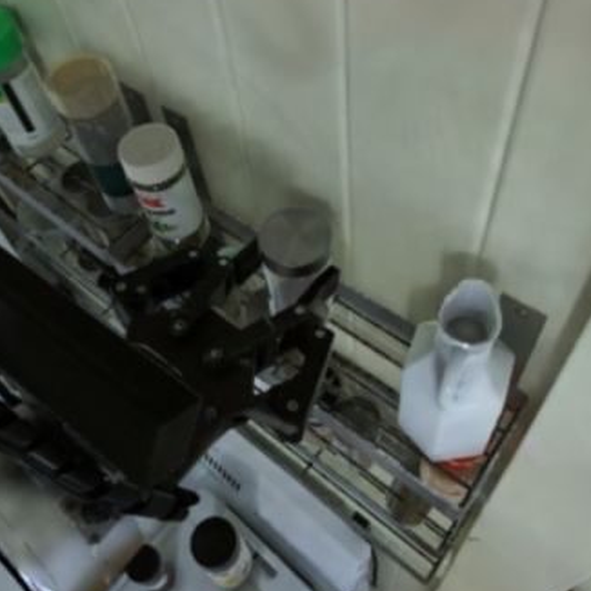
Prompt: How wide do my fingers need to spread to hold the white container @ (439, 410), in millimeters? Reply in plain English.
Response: That'd be about 53 mm.

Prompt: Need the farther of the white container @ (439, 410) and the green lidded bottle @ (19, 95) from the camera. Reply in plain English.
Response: The green lidded bottle is farther.

